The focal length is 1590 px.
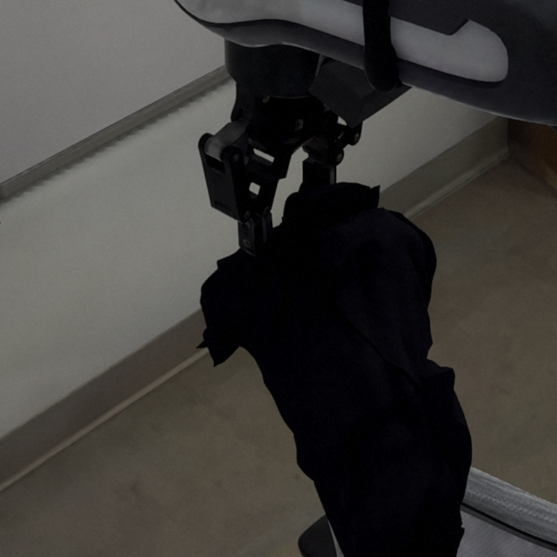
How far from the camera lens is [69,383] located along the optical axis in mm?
2721

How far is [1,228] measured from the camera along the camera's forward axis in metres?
2.468

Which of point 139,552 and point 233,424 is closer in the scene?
point 139,552

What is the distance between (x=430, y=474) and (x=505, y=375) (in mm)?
1921

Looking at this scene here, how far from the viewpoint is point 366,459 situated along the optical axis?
95.8 centimetres

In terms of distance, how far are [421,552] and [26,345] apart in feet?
5.541

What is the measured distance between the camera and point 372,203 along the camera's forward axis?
1.013 meters

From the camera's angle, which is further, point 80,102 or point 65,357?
point 65,357

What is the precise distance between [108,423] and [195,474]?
0.703 ft

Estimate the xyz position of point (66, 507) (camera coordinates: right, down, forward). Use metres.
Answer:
(-0.354, 0.383, 2.647)

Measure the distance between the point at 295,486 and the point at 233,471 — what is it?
114 millimetres

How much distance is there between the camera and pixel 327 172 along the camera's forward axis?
1.006m

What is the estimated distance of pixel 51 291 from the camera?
260.3cm

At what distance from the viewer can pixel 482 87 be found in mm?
642

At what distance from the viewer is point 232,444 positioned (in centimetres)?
274.9

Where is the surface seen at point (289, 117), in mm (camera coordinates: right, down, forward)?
(7, -95, 935)

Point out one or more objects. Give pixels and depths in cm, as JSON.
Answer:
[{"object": "black cloth", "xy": [327, 281], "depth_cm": 95.3}]

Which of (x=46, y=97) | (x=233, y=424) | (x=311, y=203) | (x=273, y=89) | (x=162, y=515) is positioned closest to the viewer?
(x=273, y=89)
